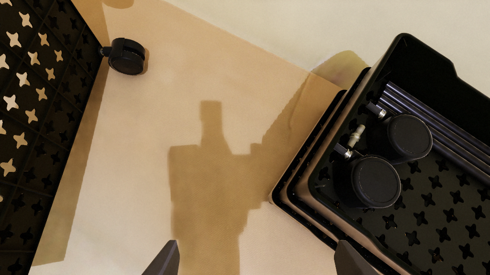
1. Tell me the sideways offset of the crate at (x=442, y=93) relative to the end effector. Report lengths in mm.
right: 204mm
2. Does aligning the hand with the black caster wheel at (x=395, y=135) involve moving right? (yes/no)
yes
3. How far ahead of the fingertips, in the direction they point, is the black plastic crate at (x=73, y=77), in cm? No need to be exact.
~21cm
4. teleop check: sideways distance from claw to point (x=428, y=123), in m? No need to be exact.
right: 0.19m
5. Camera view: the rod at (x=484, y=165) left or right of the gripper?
right
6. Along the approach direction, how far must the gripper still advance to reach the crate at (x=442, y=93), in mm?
~171mm
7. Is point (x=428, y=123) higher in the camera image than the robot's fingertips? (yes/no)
yes
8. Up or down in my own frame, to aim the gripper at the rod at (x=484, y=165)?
down
